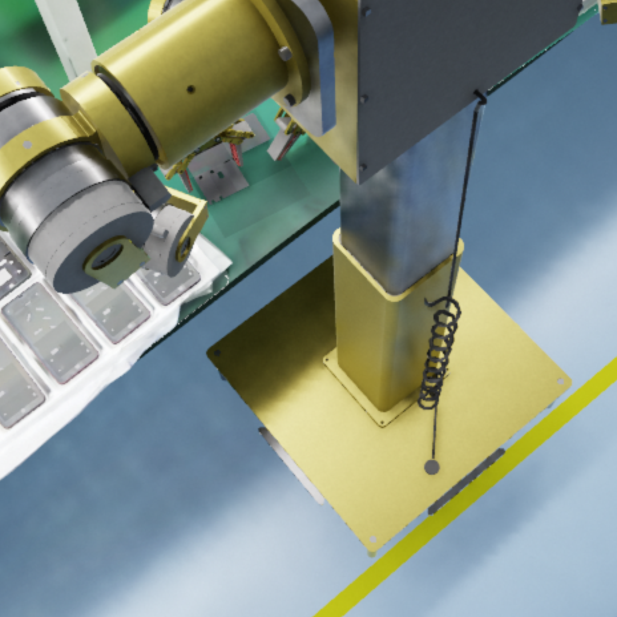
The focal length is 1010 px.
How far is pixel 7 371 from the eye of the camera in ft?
4.892

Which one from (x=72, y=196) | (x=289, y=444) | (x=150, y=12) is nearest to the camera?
(x=72, y=196)

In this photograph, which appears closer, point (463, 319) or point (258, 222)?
point (258, 222)

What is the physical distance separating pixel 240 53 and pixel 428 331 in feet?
3.050

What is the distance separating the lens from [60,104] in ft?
2.552

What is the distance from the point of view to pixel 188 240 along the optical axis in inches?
43.91

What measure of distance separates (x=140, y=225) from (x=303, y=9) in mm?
202

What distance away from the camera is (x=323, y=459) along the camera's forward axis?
6.098ft

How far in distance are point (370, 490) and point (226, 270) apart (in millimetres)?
531

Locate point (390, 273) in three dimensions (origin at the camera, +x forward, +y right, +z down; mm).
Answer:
(1356, 110, -47)

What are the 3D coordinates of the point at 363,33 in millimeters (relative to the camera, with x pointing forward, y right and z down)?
(779, 43, -212)

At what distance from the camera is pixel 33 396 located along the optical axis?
1.474m

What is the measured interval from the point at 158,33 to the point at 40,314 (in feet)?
2.744

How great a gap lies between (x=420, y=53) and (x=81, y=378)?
814 mm

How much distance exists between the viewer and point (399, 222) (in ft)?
4.000

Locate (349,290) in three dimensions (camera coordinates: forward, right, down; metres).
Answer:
(1.536, 0.062, -0.027)

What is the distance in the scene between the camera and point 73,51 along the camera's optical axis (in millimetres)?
1468

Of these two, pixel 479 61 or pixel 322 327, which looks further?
pixel 322 327

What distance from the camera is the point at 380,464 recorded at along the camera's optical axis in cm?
185.0

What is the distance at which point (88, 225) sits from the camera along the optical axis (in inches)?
28.50

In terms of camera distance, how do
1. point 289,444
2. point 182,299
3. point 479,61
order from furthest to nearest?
point 289,444
point 182,299
point 479,61

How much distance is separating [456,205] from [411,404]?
0.668 m

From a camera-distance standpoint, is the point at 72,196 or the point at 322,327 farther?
the point at 322,327
